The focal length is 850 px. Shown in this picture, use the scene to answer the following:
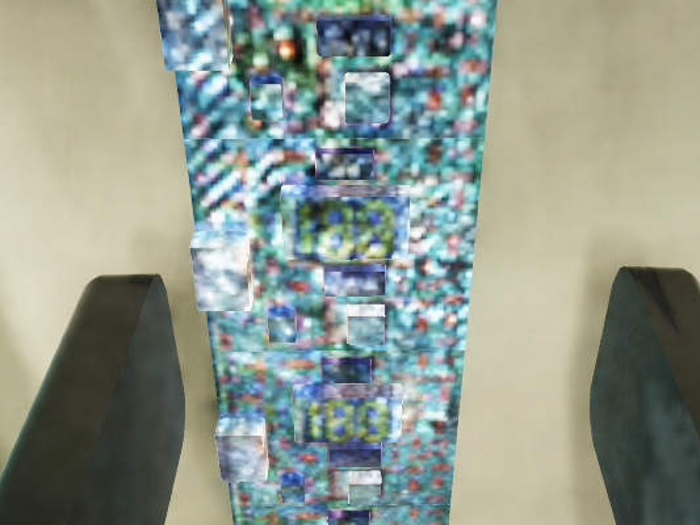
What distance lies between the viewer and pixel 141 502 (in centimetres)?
7.4

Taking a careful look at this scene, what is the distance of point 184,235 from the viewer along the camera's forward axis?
0.095 m

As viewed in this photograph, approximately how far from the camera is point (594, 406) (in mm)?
88

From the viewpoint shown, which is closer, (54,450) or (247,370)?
(54,450)

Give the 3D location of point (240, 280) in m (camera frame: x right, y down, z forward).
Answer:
(-0.012, 0.002, 0.093)

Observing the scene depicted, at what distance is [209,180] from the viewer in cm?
9.0

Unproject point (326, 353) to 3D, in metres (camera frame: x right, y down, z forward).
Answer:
(-0.003, 0.011, 0.103)

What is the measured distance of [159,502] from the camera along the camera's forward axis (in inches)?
3.16

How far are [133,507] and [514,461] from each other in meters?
0.061

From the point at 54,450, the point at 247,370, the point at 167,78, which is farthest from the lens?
the point at 247,370

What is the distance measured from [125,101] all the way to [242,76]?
0.041ft

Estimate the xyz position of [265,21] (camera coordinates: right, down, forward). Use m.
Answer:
(-0.008, -0.023, 0.080)

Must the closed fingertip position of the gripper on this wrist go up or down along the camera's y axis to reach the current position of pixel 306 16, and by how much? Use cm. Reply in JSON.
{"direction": "up", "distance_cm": 3.0}

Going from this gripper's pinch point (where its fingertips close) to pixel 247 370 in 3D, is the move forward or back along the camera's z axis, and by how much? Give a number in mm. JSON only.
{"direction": "forward", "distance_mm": 17}

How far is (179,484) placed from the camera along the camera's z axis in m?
0.119

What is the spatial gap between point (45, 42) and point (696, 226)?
2.81 inches

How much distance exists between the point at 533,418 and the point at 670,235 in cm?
3.1

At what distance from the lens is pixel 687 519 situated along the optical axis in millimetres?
62

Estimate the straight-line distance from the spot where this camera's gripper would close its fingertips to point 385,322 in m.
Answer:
0.013

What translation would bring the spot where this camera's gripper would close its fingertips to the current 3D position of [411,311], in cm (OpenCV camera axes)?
(0.3, -0.1, 1.2)

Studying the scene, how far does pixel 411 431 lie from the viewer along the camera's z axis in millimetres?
111

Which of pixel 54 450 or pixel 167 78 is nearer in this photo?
pixel 54 450

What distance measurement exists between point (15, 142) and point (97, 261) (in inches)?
0.64

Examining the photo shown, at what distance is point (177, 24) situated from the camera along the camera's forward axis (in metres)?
0.077

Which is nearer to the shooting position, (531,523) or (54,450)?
(54,450)

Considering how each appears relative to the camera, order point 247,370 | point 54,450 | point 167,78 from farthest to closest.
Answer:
point 247,370 → point 167,78 → point 54,450

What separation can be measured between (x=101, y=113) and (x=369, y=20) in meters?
0.029
